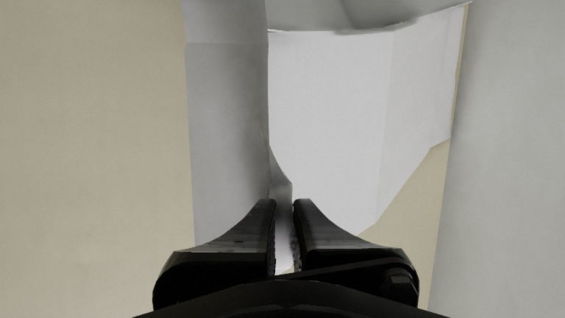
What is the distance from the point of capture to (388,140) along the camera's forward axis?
0.356m

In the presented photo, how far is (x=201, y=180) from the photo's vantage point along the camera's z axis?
0.213 metres

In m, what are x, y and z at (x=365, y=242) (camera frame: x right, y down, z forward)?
(0.021, 0.021, 0.110)

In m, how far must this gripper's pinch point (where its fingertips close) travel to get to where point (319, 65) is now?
0.134

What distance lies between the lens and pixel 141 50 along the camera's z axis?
0.358 m

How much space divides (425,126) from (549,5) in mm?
165

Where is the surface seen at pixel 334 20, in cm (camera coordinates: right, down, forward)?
(3.6, -9.5, 29.5)

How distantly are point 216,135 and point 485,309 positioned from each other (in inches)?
17.88

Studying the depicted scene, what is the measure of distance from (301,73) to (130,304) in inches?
11.10

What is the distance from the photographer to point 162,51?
1.198ft

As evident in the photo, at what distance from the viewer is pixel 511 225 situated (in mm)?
471

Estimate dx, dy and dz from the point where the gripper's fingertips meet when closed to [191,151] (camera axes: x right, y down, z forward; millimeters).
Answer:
(-47, -29, 52)

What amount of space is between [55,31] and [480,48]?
1.439 ft

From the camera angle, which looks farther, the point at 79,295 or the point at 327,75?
the point at 79,295

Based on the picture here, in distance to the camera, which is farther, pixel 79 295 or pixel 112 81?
pixel 79 295

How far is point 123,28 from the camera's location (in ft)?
1.143

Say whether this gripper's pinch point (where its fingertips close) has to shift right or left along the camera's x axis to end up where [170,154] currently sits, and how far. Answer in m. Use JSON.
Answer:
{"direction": "left", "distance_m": 0.102}

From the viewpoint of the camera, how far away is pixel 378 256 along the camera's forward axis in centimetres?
9.1

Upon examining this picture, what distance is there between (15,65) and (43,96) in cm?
2.8

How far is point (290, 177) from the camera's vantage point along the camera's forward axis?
279 millimetres

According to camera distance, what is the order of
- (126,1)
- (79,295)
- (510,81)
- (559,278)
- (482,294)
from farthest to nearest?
(482,294) > (510,81) > (559,278) > (79,295) > (126,1)

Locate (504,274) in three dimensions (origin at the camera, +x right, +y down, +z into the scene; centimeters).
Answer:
(25.0, 13.0, 48.2)

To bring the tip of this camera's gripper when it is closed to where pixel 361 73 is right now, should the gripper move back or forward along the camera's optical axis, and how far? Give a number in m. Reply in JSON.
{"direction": "forward", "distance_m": 0.133}

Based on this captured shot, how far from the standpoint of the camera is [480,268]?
0.510 m

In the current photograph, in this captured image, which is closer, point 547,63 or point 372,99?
point 372,99

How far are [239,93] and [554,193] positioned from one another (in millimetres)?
390

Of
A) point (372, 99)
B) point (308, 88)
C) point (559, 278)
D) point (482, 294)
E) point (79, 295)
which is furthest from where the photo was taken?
point (482, 294)
